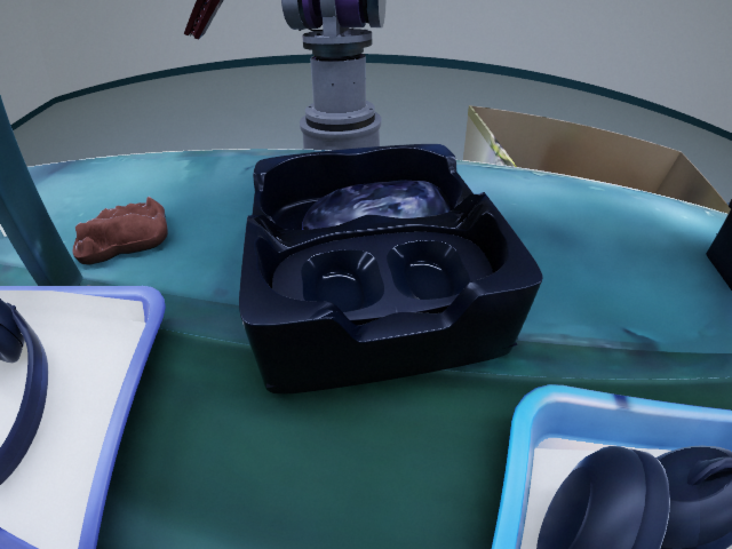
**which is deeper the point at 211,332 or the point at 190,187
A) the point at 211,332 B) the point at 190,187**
B

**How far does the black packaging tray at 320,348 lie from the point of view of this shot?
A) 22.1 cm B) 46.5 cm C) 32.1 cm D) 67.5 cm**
A

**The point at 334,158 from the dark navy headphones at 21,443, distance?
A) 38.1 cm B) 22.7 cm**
A

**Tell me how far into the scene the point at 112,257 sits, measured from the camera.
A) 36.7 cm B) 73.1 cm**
A

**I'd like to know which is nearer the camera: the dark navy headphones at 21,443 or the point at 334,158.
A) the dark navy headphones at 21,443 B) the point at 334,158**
A

